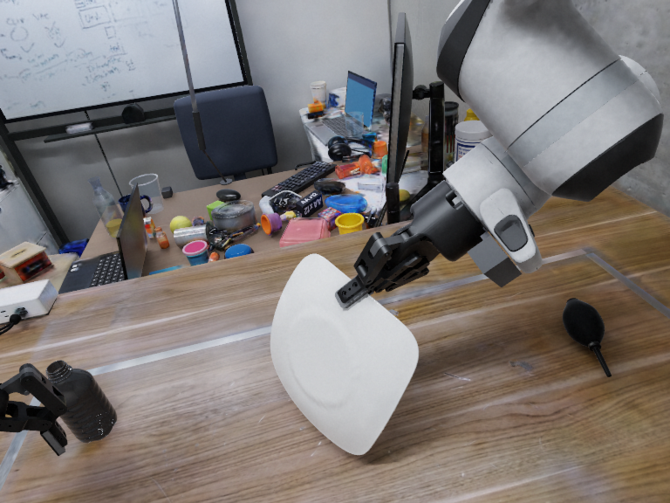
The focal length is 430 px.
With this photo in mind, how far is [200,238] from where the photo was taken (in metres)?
1.309

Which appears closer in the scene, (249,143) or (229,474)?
(229,474)

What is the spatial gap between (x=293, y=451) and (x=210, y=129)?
175.9 cm

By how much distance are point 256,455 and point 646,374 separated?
0.560 metres

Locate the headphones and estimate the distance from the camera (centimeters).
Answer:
(336, 147), 175.9 centimeters

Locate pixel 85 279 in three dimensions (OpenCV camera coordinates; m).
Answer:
(-0.711, 0.081, 1.216)

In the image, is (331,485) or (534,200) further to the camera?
(331,485)

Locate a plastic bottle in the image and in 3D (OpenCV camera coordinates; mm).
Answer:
(80, 385), at (-344, 181, 577)

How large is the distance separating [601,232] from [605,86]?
731mm

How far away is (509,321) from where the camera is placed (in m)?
0.722

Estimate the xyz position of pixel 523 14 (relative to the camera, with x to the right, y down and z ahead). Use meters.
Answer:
(0.126, -0.158, 0.285)

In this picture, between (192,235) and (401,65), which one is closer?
(401,65)

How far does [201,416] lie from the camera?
25.14 inches

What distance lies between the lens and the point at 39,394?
41.5cm

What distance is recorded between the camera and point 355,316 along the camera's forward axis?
1.569 ft

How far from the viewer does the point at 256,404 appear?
64.3cm

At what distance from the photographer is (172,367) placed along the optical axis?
2.385ft

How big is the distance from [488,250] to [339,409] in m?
0.262

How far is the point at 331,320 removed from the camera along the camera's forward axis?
49.6cm

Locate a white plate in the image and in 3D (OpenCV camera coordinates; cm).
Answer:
[371,375], at (4.0, 13.7, 47.0)
